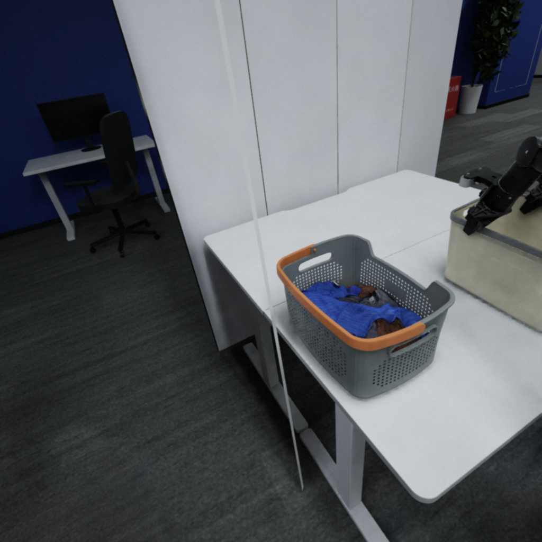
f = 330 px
1. Any idea how wide the grey perforated basket @ (358,362) is?
~40.7 cm
